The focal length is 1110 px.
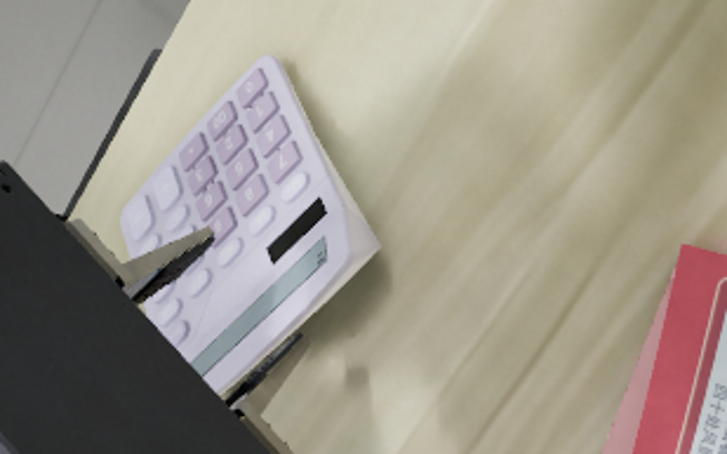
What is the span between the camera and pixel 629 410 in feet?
1.276

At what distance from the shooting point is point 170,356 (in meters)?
0.323

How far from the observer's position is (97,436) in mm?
276

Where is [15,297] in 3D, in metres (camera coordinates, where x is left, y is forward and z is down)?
(0.093, 0.289, 0.019)

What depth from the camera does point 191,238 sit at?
1.308ft

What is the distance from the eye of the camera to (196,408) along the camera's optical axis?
0.315 m

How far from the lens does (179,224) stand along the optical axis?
516 millimetres

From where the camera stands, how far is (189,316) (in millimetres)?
491

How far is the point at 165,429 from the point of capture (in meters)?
0.298

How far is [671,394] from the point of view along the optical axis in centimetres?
37.9
